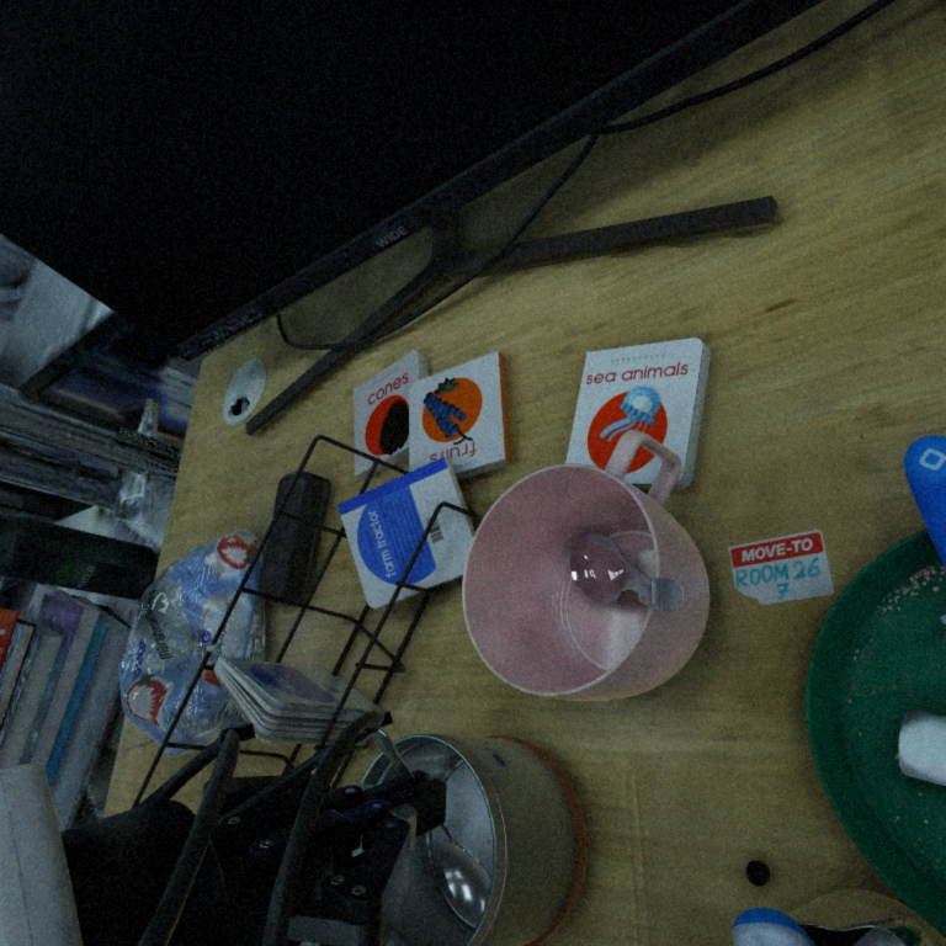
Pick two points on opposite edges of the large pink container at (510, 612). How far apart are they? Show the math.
Real size ≈ 13.6 cm
Edge pixels: (462, 602), (697, 547)
Size in pixels = √((697 − 462)² + (602 − 547)²) = 241 px
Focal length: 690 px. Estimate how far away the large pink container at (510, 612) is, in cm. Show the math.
Depth = focal length × real size ÷ size in pixels = 690 × 13.6 ÷ 241 = 38.9 cm
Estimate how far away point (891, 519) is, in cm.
35.1
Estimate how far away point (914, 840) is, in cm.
30.2
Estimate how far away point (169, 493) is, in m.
1.045
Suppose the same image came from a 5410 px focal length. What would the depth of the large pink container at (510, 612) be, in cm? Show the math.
Depth = focal length × real size ÷ size in pixels = 5410 × 13.6 ÷ 241 = 305.3 cm
